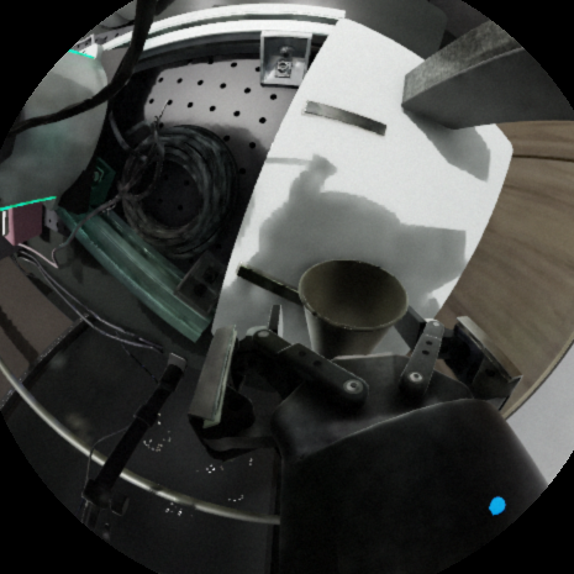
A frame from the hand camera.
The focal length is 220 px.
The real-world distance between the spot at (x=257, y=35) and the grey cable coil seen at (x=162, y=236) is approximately 7.9 in.
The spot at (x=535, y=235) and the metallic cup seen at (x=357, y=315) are 13.4 in apart.
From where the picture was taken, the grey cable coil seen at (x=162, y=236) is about 7.4 in away.
